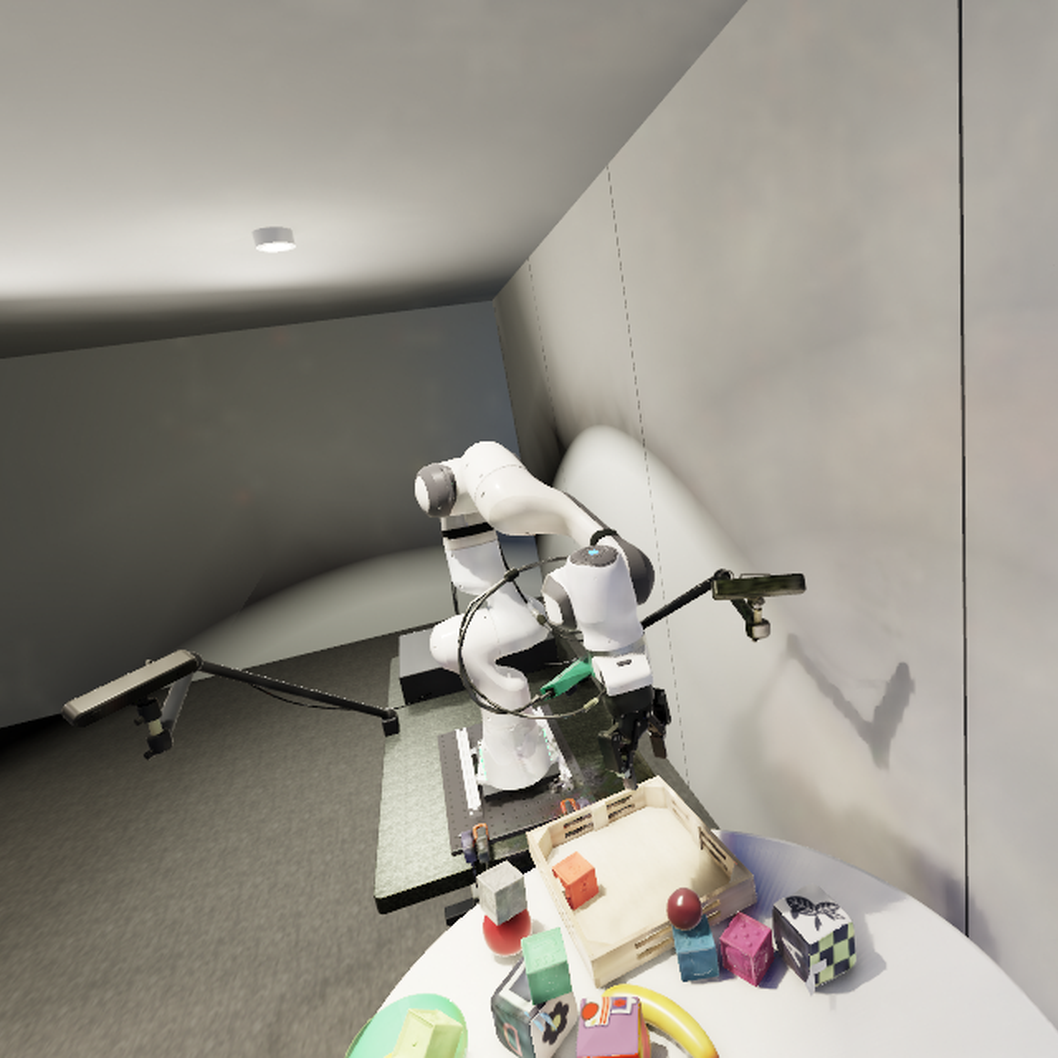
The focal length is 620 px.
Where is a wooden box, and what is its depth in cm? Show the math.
Location: (630, 873)
Edge pixels: (558, 911), (713, 834)
Size in pixels = √((713 − 558)² + (911 − 834)²) = 173 px
Real size ≈ 28.4 cm
Depth = focal length × real size ÷ size in pixels = 620 × 28.4 ÷ 173 = 101.8 cm
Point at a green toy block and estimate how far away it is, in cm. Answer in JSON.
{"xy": [552, 967], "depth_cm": 78.7}
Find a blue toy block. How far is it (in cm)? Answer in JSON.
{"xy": [695, 941], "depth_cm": 87.3}
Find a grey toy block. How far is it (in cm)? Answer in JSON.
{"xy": [500, 890], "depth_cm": 91.9}
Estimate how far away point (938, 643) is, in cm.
121.0
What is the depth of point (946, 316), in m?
1.038
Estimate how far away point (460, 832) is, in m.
1.277
